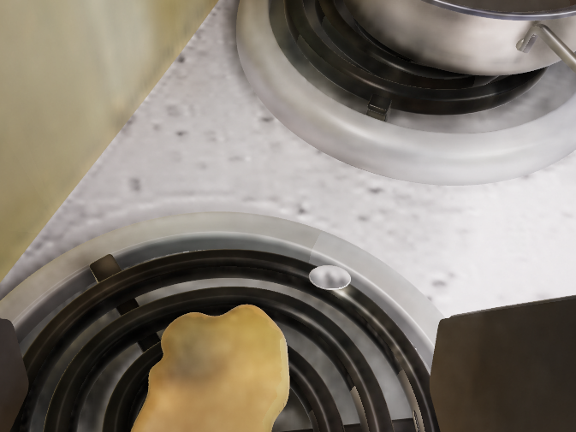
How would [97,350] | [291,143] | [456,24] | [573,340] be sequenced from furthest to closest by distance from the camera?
[291,143] > [456,24] > [97,350] > [573,340]

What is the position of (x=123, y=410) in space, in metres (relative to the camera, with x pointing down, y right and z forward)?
(0.042, -0.035, 0.137)

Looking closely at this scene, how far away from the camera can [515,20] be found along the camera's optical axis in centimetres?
16.8

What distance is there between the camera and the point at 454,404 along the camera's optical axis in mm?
71

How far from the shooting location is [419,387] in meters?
0.143

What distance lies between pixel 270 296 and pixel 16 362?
3.15 inches

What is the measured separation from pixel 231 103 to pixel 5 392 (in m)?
0.149

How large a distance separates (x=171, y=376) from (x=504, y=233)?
0.112 m

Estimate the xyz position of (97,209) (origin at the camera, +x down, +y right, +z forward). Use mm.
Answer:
(-2, -56, 187)

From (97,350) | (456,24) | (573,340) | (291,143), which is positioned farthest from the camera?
(291,143)

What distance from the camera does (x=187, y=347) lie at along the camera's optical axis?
0.407 ft

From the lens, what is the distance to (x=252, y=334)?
126 millimetres

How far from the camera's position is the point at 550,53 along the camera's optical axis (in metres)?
0.187

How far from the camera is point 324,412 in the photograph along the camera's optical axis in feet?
0.455

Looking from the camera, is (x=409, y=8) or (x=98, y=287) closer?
(x=98, y=287)

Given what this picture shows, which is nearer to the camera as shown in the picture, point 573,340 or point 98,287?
point 573,340

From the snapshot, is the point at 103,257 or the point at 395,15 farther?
the point at 395,15

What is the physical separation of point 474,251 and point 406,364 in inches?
2.08

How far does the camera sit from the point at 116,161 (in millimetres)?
197

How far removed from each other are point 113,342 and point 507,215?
0.119 meters

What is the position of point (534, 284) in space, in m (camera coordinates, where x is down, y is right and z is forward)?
(0.019, 0.069, 0.180)

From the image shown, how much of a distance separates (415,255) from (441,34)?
0.063 meters

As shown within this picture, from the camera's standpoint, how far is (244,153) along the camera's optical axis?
20.1 centimetres
